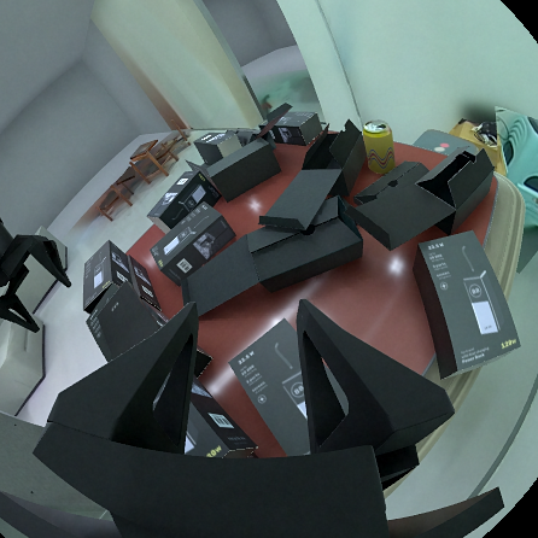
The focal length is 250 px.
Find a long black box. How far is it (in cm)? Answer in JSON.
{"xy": [228, 273], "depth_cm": 44.0}
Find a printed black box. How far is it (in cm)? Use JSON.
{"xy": [204, 243], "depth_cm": 54.2}
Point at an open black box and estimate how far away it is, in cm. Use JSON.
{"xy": [450, 197], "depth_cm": 37.1}
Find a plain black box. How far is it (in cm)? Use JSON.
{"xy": [250, 170], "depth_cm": 62.9}
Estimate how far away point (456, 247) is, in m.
0.258
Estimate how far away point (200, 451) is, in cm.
19.6
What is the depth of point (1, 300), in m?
0.239
